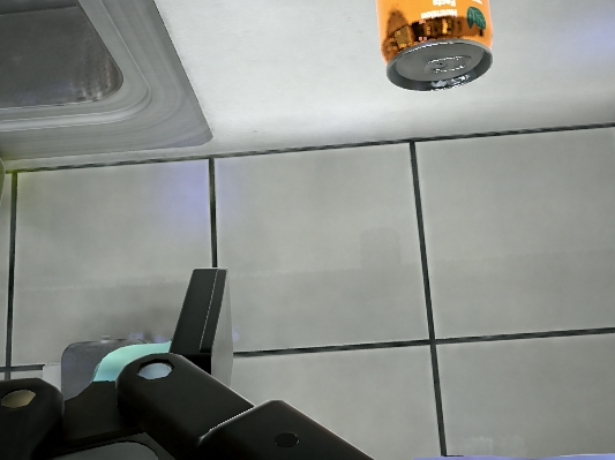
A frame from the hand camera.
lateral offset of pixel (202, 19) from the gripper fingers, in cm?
That's 9.2 cm left.

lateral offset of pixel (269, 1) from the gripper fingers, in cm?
That's 4.5 cm left.

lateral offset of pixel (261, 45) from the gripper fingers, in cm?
That's 5.3 cm left.

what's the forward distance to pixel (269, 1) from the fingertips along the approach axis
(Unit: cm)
Estimated 39.1 cm.

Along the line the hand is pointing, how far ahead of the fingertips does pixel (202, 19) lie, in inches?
15.9 in along the approach axis.

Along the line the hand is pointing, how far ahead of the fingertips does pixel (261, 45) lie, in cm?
Around 43.8 cm forward.

